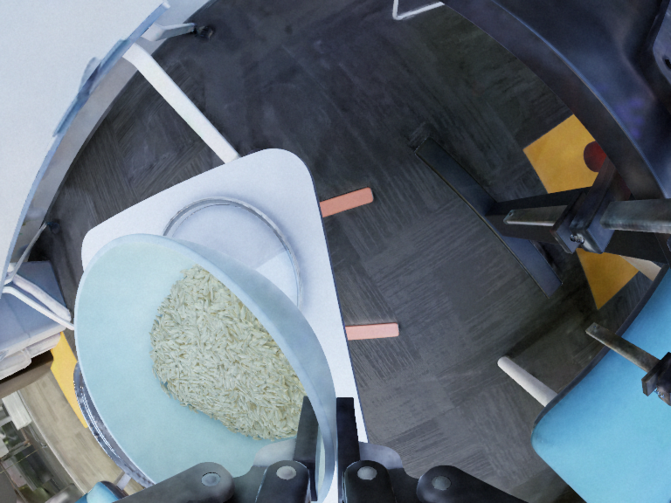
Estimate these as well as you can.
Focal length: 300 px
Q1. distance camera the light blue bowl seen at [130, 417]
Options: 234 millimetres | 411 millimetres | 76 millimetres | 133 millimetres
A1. 133 millimetres

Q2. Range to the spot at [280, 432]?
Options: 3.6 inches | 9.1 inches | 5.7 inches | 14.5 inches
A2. 5.7 inches

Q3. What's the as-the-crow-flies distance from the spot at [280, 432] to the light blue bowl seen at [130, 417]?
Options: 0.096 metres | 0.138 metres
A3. 0.096 metres

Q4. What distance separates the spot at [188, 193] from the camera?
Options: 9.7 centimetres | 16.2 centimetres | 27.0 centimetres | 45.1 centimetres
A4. 27.0 centimetres

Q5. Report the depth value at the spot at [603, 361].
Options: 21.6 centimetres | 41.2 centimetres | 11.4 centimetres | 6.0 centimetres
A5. 41.2 centimetres

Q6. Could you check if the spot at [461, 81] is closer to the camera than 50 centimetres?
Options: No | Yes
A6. No

